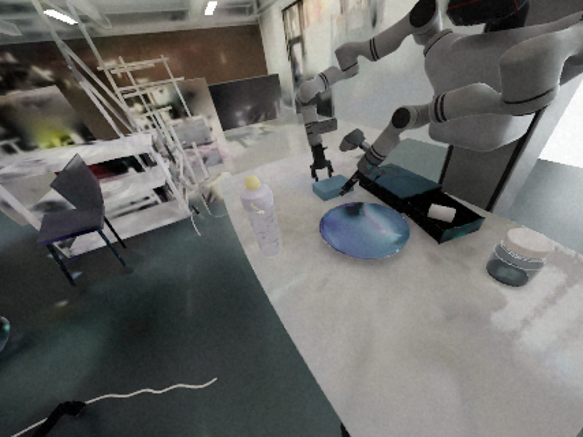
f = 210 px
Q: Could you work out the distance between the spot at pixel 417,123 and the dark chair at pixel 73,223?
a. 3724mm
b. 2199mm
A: b
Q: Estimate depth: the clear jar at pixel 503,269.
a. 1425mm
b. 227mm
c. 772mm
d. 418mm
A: d
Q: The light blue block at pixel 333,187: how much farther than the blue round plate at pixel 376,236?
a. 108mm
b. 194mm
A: b
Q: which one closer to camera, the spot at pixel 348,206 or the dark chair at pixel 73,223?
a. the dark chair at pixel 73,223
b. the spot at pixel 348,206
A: b
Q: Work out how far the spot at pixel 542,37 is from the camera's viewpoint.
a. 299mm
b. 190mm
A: a
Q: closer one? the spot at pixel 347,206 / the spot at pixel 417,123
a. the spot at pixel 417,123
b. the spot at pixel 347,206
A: a
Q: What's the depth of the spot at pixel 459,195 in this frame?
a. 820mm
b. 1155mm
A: a
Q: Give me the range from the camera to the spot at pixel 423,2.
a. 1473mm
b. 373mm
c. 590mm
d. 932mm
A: c
